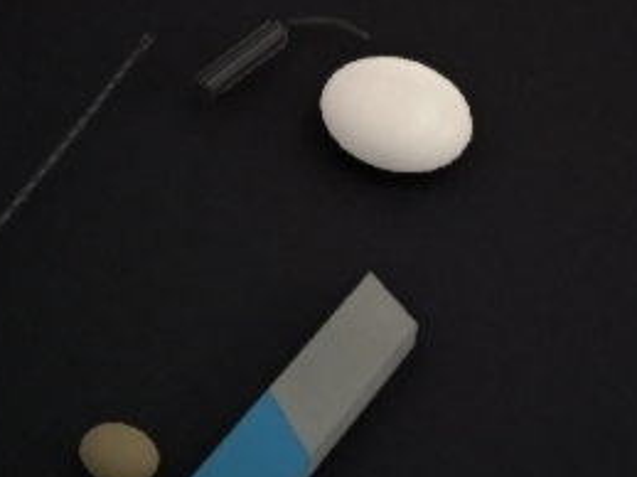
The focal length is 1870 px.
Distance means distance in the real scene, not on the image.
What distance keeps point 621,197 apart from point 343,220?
10.2 centimetres

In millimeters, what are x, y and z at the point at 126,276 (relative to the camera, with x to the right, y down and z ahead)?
(-66, 13, 651)

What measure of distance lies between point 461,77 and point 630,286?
4.12 inches

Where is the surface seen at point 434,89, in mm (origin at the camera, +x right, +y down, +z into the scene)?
(41, -53, 662)

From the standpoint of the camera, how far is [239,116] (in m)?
0.69

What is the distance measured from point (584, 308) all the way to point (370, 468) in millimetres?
97

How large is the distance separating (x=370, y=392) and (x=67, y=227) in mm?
123

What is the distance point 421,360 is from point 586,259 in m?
0.07

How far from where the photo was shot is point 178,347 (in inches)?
25.14

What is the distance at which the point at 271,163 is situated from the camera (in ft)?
2.22

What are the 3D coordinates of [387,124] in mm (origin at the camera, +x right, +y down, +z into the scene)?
(24, -40, 655)

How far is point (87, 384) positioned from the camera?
2.068 feet

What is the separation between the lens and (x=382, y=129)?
0.66 m

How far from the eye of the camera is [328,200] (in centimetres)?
67.0

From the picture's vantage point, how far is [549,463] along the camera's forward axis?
0.62m

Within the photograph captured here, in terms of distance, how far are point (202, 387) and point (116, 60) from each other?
0.449ft

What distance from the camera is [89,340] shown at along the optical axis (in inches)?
25.14

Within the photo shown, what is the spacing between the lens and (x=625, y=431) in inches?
24.83
